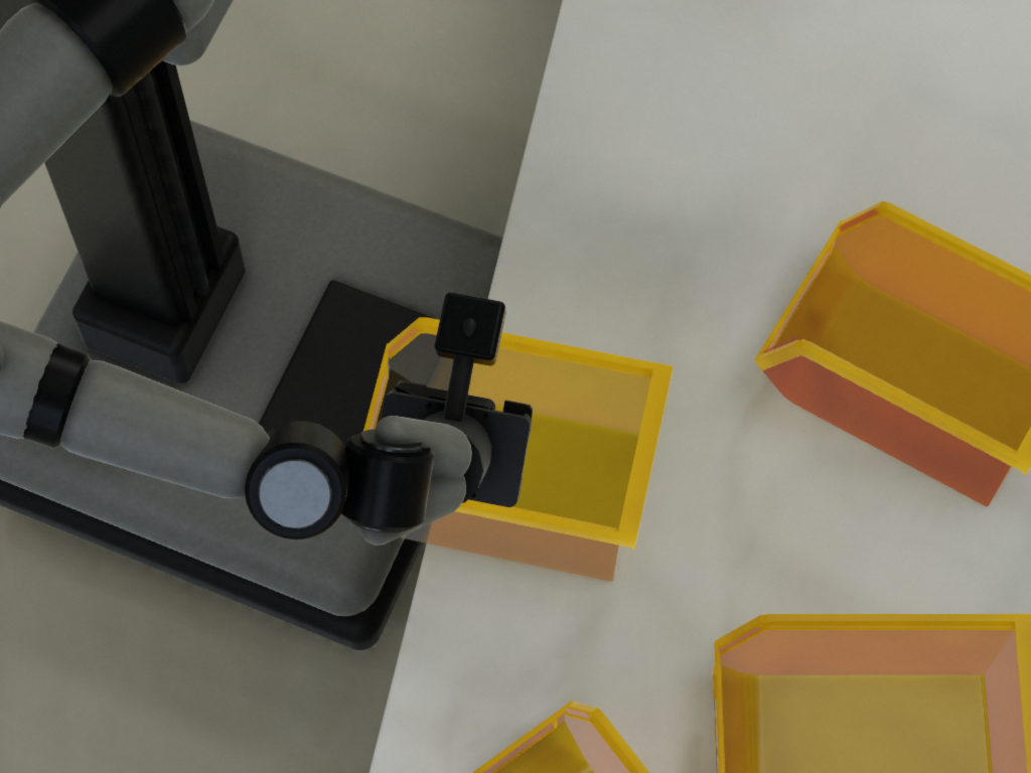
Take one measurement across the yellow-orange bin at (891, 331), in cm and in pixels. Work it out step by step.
Actual size ~ 18.3 cm
Edges: (874, 446), (980, 249)
Apparent size = sqrt((980 - 874)**2 + (446 - 249)**2) = 224 px
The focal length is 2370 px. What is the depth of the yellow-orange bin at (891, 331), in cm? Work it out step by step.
Depth = focal length * actual size / apparent size = 2370 * 18.3 / 224 = 193.6 cm
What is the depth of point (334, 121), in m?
2.93
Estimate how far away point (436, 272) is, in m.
2.63
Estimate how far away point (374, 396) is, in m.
1.89
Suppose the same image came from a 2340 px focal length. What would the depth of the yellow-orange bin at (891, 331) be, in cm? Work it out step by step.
Depth = focal length * actual size / apparent size = 2340 * 18.3 / 224 = 191.2 cm
